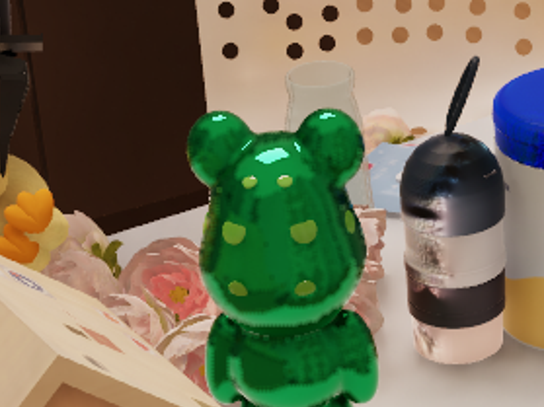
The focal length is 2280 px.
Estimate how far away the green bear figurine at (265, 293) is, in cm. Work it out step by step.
True span ≈ 9.6 cm
Edge pixels: (211, 297), (356, 287)
Span in the image = √((356 - 211)² + (297 - 287)²) = 145 px
Distance = focal length · true span / span in the image = 2280 · 9.6 / 145 = 151.0 cm
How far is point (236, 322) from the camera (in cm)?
152.2
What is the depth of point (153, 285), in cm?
177.4
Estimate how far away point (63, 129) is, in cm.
337.8
